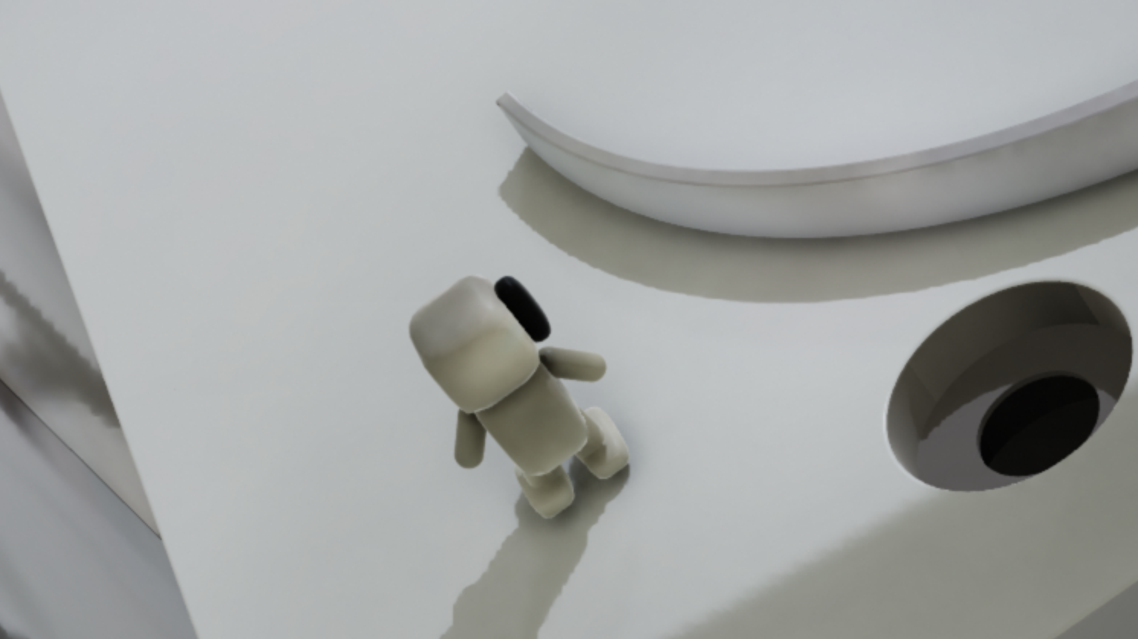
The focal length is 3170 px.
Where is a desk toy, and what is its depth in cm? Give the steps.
Position in the image: (476, 350)
Endpoints: (457, 416), (605, 360)
Span in the image = √((605 - 457)² + (416 - 360)²) = 158 px
True span ≈ 4.2 cm
Depth = focal length · true span / span in the image = 3170 · 4.2 / 158 = 84.3 cm
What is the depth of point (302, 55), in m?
1.060
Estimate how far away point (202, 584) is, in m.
0.911
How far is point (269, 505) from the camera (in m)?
0.917
